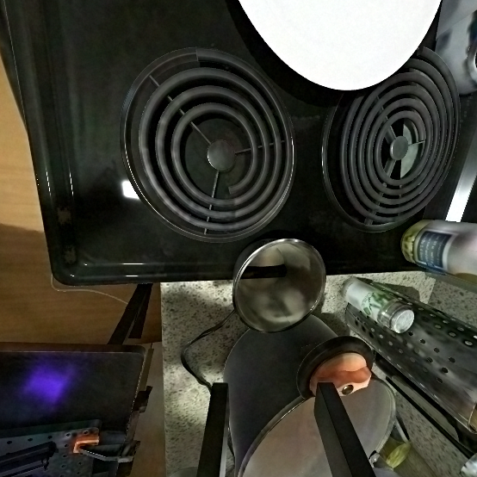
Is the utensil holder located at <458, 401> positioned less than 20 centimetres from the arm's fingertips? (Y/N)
N

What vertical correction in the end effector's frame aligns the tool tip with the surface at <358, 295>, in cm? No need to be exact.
7 centimetres down

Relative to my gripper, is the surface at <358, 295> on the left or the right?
right

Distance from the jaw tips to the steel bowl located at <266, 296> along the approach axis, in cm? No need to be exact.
14 centimetres

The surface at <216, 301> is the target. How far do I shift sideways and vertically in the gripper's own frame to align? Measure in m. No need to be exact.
0.06 metres to the left / 0.07 metres down

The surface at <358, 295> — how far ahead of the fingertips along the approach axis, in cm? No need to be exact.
21 centimetres

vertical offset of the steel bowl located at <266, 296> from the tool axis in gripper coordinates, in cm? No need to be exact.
4 centimetres down

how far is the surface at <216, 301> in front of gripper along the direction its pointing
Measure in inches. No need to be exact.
7 inches

